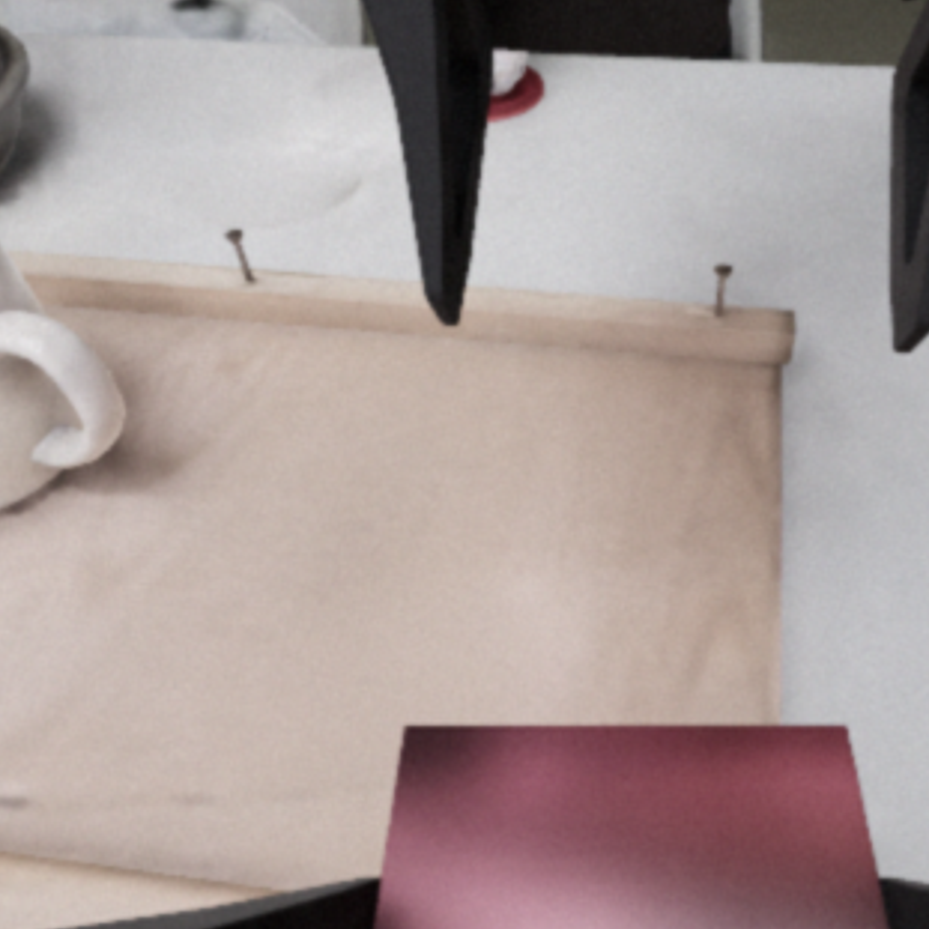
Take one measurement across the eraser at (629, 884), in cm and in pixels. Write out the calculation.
Real span ~ 5.7 cm
Edges: (380, 884), (877, 884)
Span in the image = 877 - 380 = 497 px
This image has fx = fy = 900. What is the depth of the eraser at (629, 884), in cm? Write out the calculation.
Distance = focal length * real span / span in the image = 900 * 5.7 / 497 = 10.3 cm
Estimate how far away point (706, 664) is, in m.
0.29
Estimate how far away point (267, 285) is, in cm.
39.5
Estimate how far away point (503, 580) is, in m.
0.31
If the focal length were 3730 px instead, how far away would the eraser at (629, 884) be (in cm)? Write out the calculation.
Distance = focal length * real span / span in the image = 3730 * 5.7 / 497 = 42.8 cm
